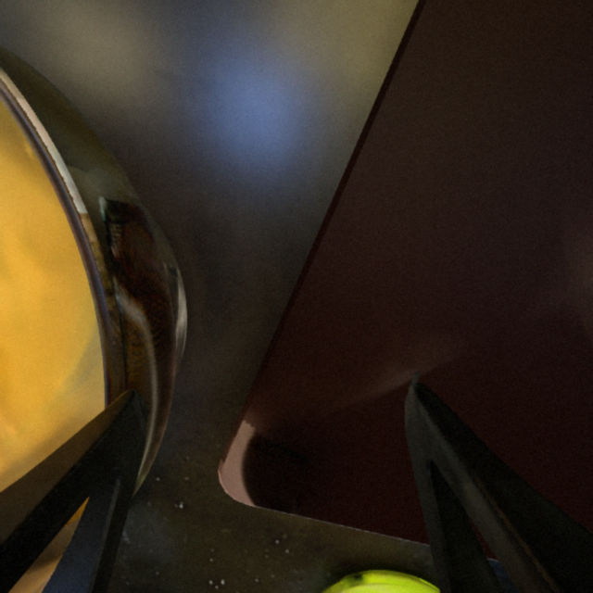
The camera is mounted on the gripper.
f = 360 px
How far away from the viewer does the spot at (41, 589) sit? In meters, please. 0.147
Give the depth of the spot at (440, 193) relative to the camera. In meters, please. 0.184
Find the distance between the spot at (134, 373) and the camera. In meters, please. 0.141
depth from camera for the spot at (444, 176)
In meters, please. 0.183
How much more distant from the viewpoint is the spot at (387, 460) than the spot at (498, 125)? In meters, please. 0.033
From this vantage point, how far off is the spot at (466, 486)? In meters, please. 0.070
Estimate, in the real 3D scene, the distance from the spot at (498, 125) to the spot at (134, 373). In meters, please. 0.201
